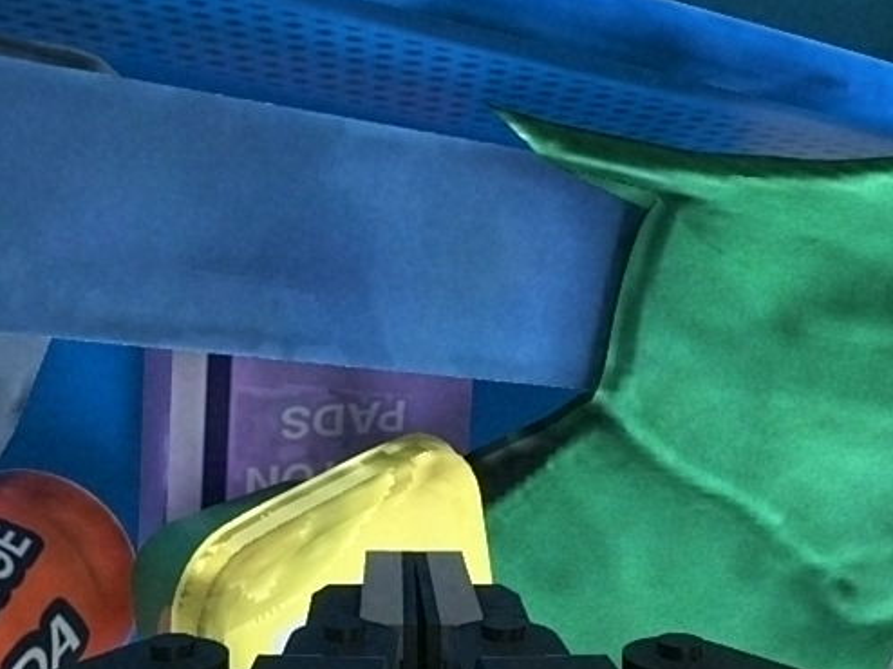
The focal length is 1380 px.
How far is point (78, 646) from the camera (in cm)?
27.9
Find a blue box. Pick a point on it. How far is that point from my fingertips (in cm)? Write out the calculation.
Where the fingertips would meet: at (414, 637), depth ≈ 18.7 cm
Blue box: at (241, 203), depth ≈ 27.5 cm
Forward = object depth − fingertip depth = 27.5 − 18.7 = 8.8 cm
Right of the fingertips ≈ -3.2 cm
Down from the fingertips ≈ -5.9 cm
Total distance = √(forward² + right² + down²) = √(8.8² + (-3.2)² + (-5.9)²) = 11.1 cm
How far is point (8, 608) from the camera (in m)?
0.261
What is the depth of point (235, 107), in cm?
27.2
